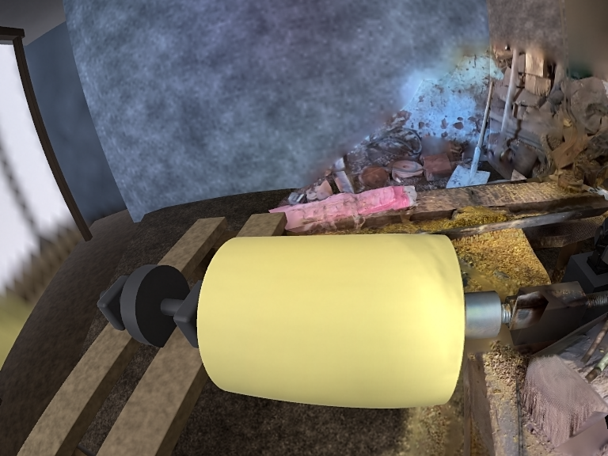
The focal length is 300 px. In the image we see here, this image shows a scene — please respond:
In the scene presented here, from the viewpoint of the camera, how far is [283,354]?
42.2 centimetres

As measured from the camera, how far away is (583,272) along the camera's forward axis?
1.838ft

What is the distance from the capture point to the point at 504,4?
3.880 feet

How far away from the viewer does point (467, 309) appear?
1.529ft

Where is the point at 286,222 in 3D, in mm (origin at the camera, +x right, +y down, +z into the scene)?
(-71, -20, 1197)

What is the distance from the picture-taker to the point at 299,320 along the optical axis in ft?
1.389

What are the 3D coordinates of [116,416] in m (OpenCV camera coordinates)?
(-0.701, 0.707, 0.822)

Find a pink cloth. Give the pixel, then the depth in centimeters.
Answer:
(308,213), 122.3 centimeters

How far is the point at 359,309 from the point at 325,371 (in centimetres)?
10.7

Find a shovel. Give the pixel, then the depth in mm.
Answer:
(472, 177), 1671 mm

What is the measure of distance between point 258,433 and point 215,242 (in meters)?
0.750

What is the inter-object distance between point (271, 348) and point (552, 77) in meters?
1.616

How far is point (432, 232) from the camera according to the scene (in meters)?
0.822

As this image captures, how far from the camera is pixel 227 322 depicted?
45.0 centimetres

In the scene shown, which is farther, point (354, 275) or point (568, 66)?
point (568, 66)

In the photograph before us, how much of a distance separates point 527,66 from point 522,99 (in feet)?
0.719

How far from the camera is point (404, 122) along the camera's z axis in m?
1.998

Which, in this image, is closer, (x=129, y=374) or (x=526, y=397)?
(x=526, y=397)

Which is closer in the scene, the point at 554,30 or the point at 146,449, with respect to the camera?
the point at 146,449
